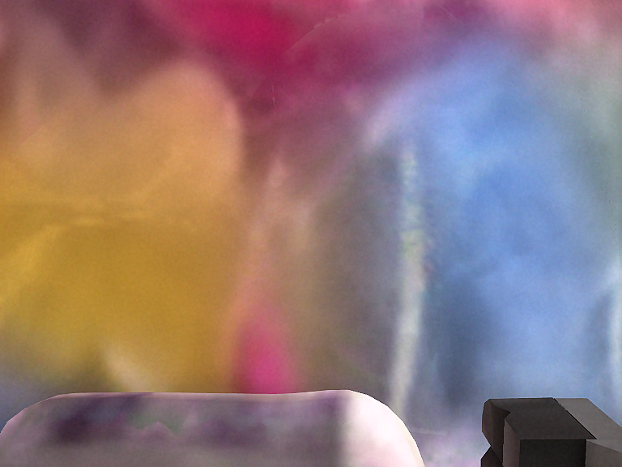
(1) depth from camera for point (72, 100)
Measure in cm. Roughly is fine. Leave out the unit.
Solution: 13
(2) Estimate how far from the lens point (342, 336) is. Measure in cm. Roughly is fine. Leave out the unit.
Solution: 11
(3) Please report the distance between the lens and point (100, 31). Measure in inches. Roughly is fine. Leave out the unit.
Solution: 5
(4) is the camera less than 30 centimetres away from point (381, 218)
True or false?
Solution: True
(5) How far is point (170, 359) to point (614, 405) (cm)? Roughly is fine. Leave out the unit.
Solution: 8
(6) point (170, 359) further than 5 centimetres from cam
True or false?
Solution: True
